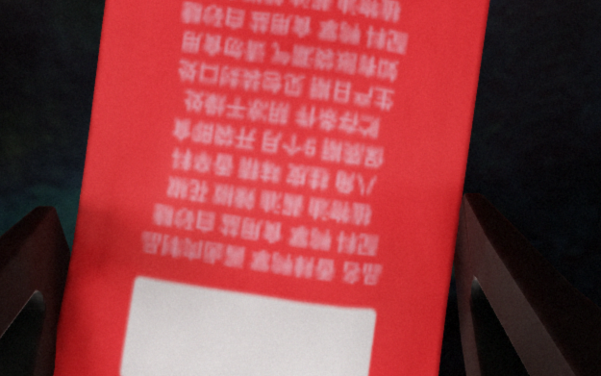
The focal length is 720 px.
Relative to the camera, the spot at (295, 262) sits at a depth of 12.2 cm.
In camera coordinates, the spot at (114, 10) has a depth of 12.6 cm.
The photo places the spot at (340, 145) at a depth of 12.1 cm.
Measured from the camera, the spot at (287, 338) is 12.3 cm away.
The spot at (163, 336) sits 12.5 cm from the camera.
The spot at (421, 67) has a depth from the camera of 12.5 cm.
